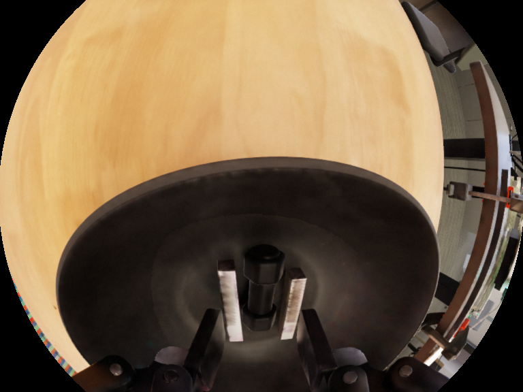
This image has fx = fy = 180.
Measured left/right from the fingertips, the short bar at pixel (x=231, y=319) sits 17mm left.
Lining the jaws up with pixel (x=425, y=120) requires a translation of 158mm right and 133mm up.
Compared with the jaws, pixel (x=312, y=51) is off to the right.
The separation between the fingertips and pixel (x=263, y=60) measures 143mm.
The gripper-frame vertical offset from the gripper line to pixel (x=312, y=51) comes out to 156mm up.
